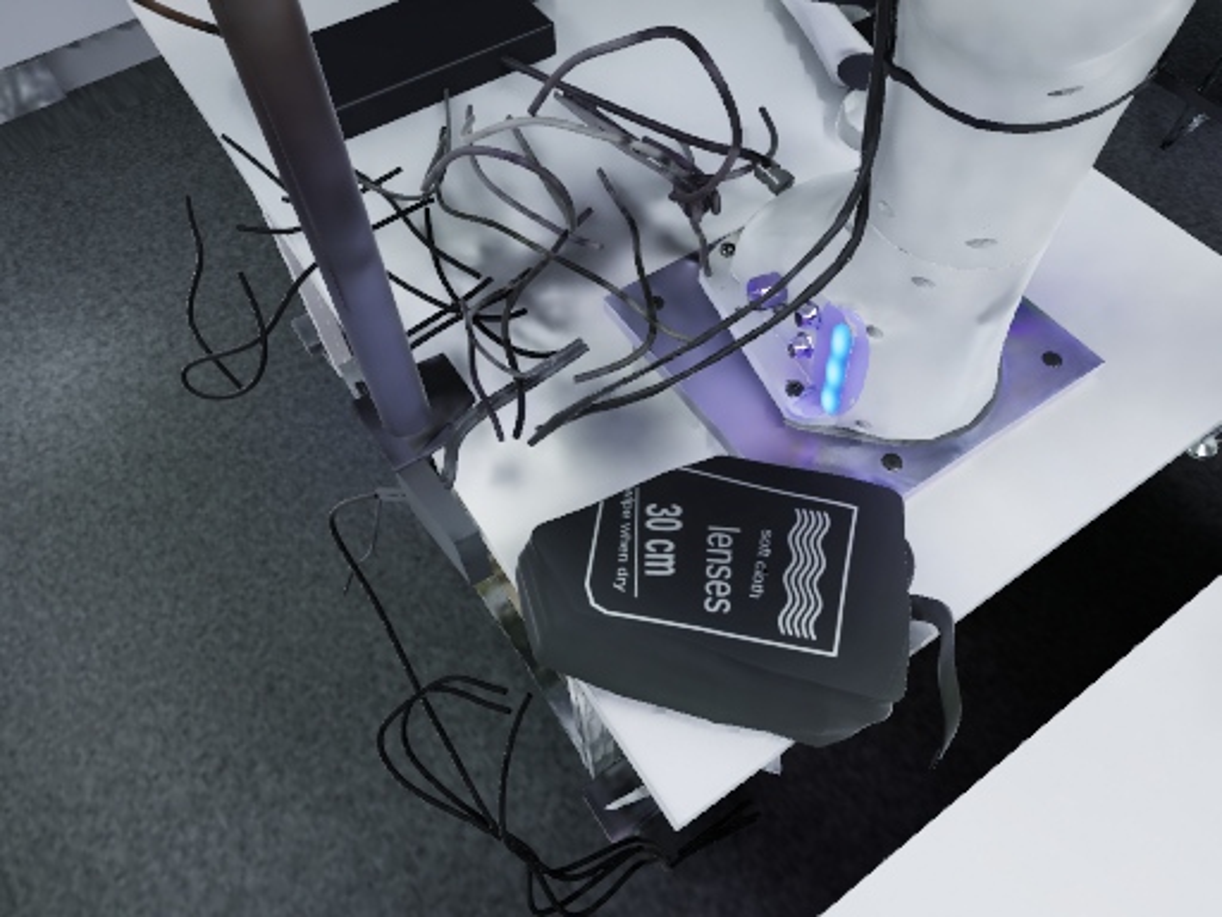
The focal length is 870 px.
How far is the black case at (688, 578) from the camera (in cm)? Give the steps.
Actual size ≈ 24.9 cm
Edges: (528, 542), (954, 639)
Size in the image = √((954 − 528)² + (639 − 542)²) = 437 px
Depth = focal length × actual size / size in the image = 870 × 24.9 / 437 = 49.6 cm
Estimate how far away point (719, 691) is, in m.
0.47
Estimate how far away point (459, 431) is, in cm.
59.5
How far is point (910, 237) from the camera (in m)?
0.46
